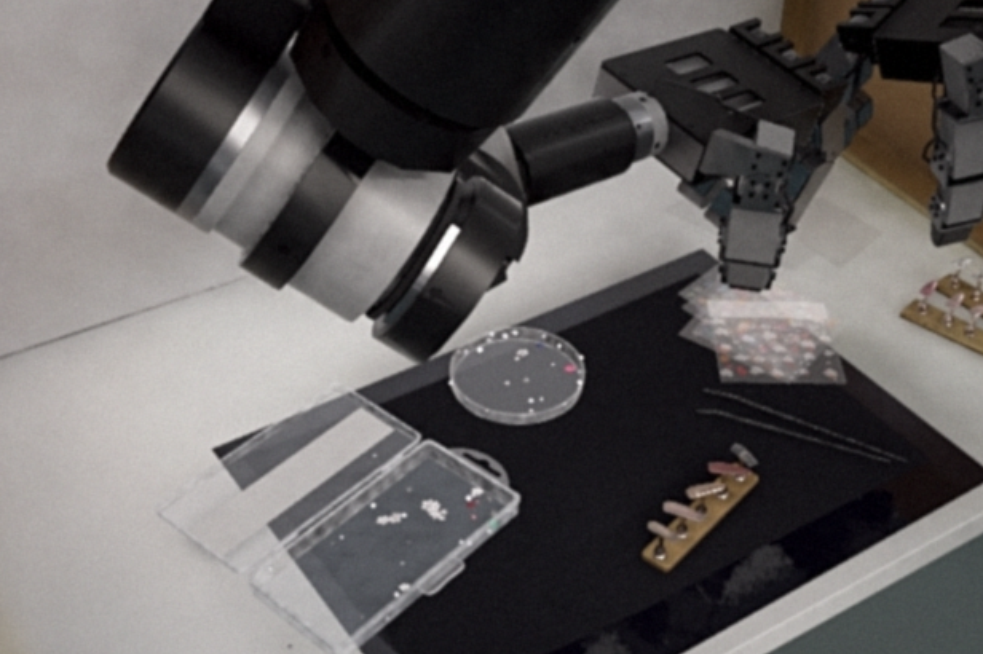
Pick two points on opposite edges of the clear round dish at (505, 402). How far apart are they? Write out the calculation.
Physical size: about 10.1 cm
Edge pixels: (450, 375), (583, 375)
Apparent size = 583 - 450 = 133 px
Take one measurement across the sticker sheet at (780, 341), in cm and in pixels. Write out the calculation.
Physical size: about 9.7 cm
Edge pixels: (714, 341), (834, 341)
Apparent size = 834 - 714 = 120 px
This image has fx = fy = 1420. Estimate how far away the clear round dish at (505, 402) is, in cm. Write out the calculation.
Distance = focal length * physical size / apparent size = 1420 * 10.1 / 133 = 107.8 cm
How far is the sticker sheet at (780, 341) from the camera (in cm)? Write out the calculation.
Distance = focal length * physical size / apparent size = 1420 * 9.7 / 120 = 114.8 cm
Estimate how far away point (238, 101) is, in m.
0.480
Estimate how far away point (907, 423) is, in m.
1.065
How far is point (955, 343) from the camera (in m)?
1.145
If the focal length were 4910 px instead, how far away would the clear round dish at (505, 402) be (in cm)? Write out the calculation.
Distance = focal length * physical size / apparent size = 4910 * 10.1 / 133 = 372.9 cm
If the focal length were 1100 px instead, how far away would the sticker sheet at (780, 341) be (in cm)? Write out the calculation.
Distance = focal length * physical size / apparent size = 1100 * 9.7 / 120 = 88.9 cm
